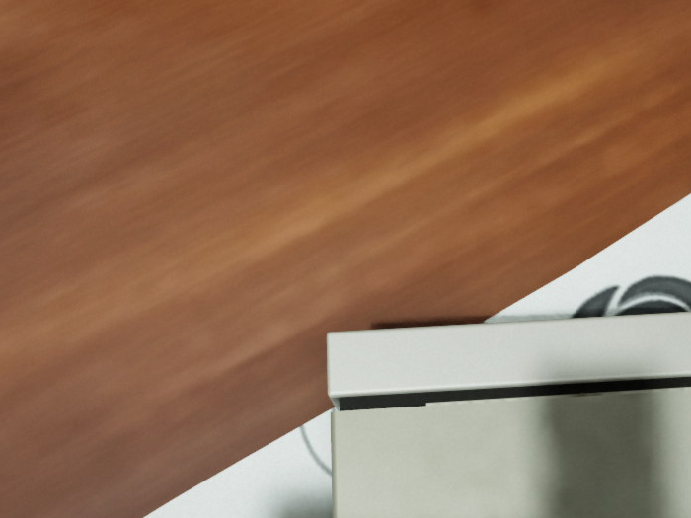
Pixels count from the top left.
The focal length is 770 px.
How far is pixel (68, 17) from me, looking through this camera? 0.278 m
Could you work out the distance between pixel (25, 168) and pixel (261, 515)? 0.134 m
If you measured from the camera, would pixel (25, 168) or pixel (261, 515) be closer? pixel (261, 515)
At what distance from the camera does pixel (75, 259) appear? 0.245 m
Camera-to-pixel (563, 233) range? 0.234 m
What's the depth of pixel (621, 415) in this frame? 0.169 m
Give the depth of pixel (633, 161) relative to the camera. 0.240 m
